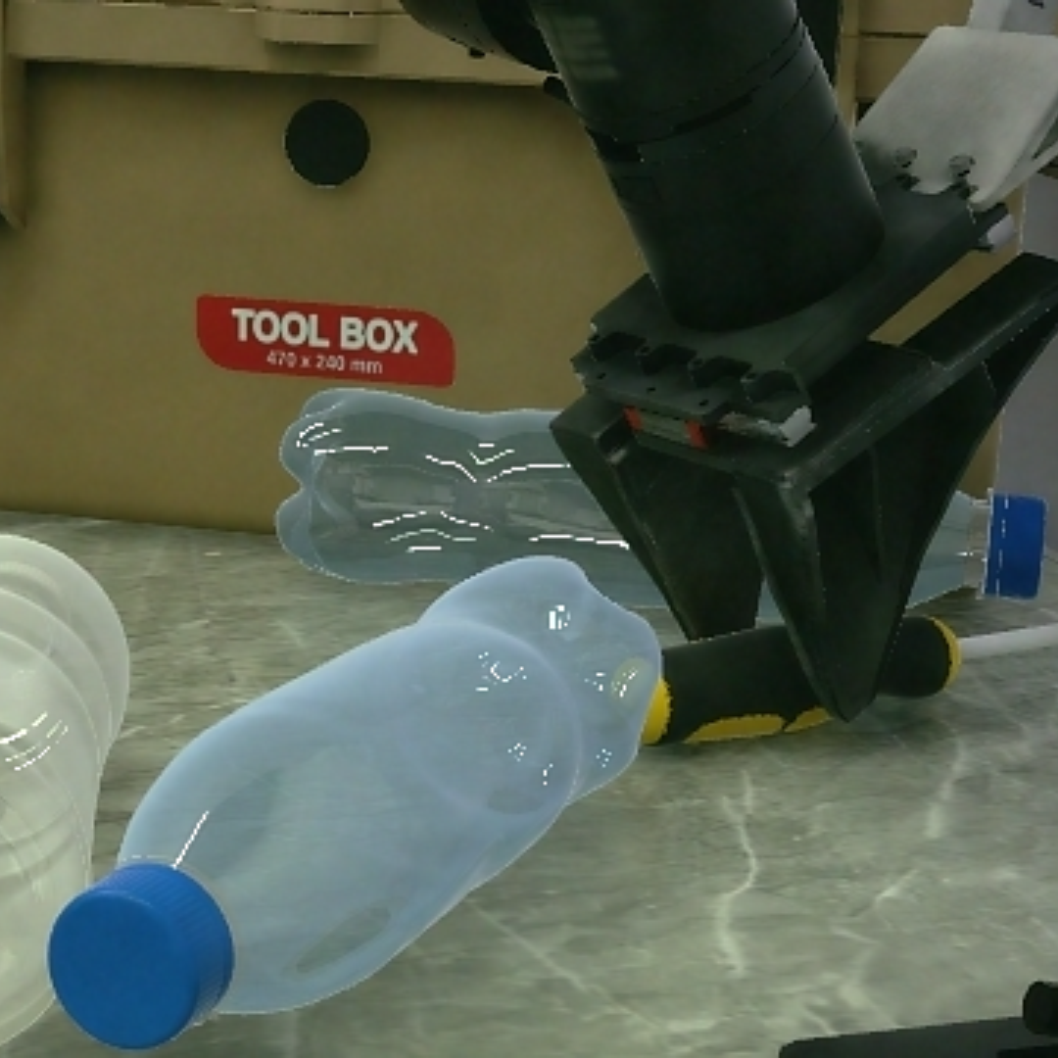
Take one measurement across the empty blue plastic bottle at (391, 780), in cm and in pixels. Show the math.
True size ≈ 5.5 cm
Edge pixels: (313, 670), (470, 892)
Apparent size = √((470 − 313)² + (892 − 670)²) = 272 px
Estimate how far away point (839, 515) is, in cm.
68.2
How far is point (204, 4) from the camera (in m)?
0.862
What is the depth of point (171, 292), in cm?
89.7
